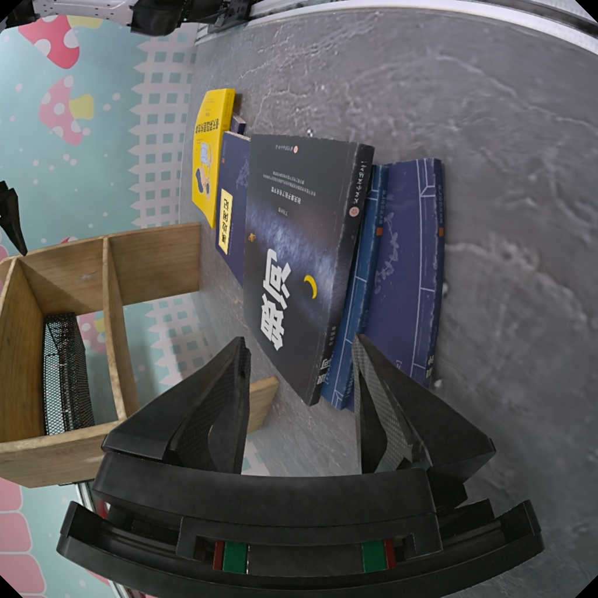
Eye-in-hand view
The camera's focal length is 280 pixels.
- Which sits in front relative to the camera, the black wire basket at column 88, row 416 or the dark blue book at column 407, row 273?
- The dark blue book
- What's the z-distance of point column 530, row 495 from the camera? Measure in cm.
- 9.5 cm
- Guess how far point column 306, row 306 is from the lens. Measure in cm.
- 20.8 cm
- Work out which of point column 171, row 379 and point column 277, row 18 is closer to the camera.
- Point column 277, row 18
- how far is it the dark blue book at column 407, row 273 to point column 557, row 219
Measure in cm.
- 8.7 cm
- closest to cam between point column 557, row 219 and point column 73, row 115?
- Point column 557, row 219
